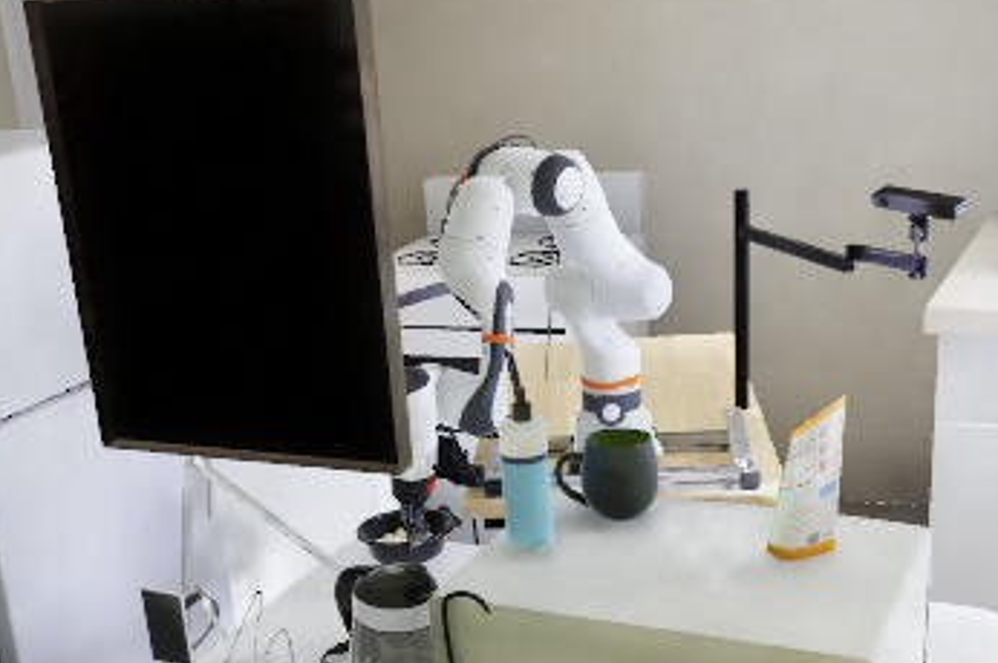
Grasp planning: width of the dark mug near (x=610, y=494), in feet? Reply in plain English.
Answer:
The width across the dark mug near (x=610, y=494) works out to 0.5 ft.
